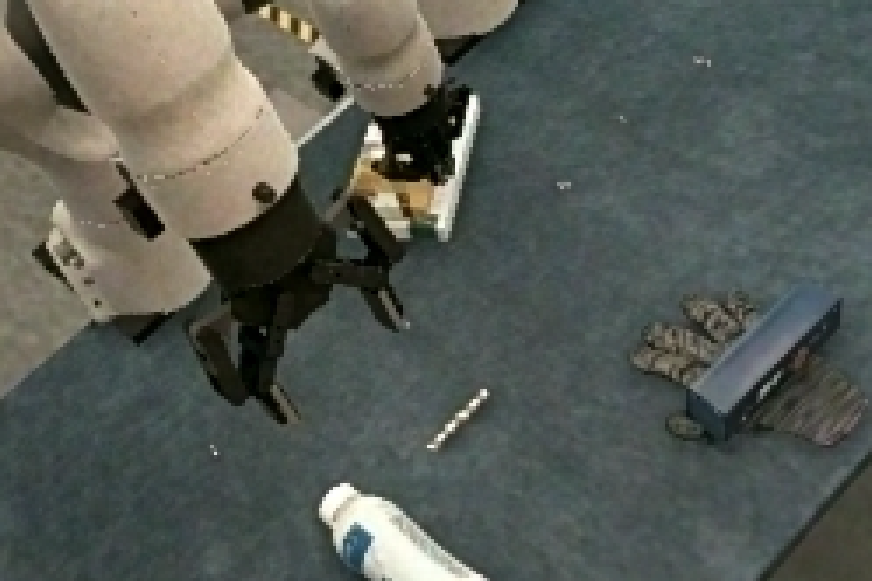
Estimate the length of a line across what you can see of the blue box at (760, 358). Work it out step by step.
Physical span ≈ 17.0 cm
Endpoints: (696, 423), (829, 291)
Span in the image = √((829 - 696)² + (423 - 291)²) = 187 px
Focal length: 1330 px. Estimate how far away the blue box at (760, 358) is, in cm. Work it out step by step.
Distance from the camera = focal length · physical span / span in the image = 1330 · 17.0 / 187 = 120.9 cm
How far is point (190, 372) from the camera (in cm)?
140.1
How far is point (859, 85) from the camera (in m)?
1.410
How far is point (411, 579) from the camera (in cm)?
112.6
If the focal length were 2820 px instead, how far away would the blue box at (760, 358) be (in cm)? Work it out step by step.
Distance from the camera = focal length · physical span / span in the image = 2820 · 17.0 / 187 = 256.4 cm
